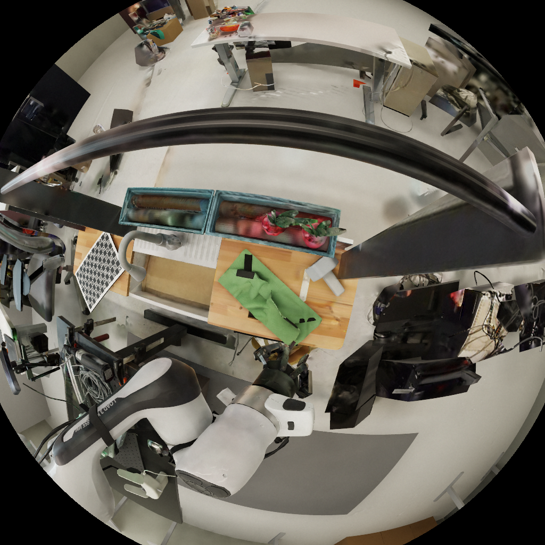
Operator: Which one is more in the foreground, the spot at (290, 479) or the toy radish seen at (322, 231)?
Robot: The toy radish seen at (322, 231) is the nearer one.
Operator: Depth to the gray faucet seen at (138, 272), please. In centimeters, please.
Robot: Around 43.4 cm.
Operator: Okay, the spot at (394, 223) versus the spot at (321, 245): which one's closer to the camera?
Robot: The spot at (321, 245) is nearer.
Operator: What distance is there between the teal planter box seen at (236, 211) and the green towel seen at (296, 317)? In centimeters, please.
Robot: Roughly 31.5 cm in a straight line.
